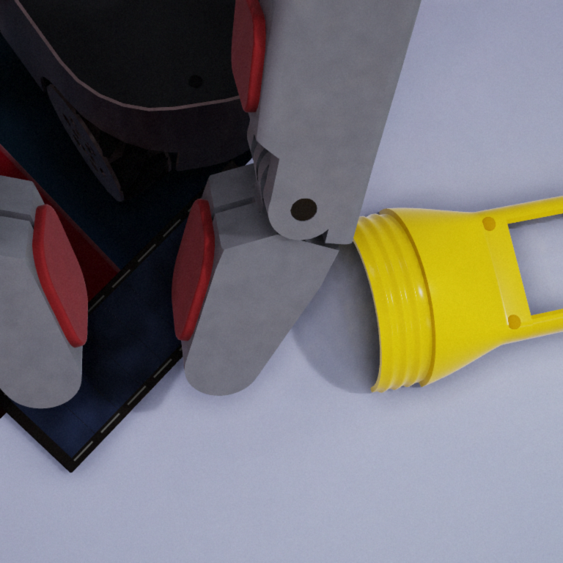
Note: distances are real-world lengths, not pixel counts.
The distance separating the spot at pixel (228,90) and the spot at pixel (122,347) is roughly 57.3 centimeters.
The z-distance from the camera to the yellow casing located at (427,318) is 24.5 centimeters.
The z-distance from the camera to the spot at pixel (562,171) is 28.6 centimeters.
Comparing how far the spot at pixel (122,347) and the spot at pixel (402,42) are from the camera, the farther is the spot at pixel (122,347).
